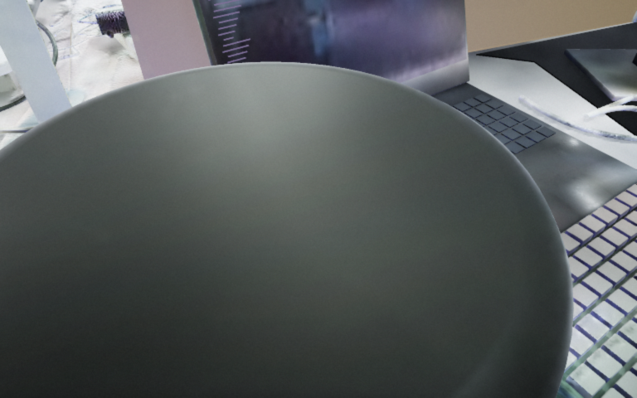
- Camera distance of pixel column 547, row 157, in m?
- The depth is 0.462m.
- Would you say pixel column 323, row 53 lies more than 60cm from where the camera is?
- No
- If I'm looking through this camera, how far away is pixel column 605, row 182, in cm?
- It's 43.0cm away.
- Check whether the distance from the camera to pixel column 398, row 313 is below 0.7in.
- No
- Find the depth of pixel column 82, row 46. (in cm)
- It's 75.1cm away.
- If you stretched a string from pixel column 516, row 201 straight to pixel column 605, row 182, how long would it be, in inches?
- 18.4in
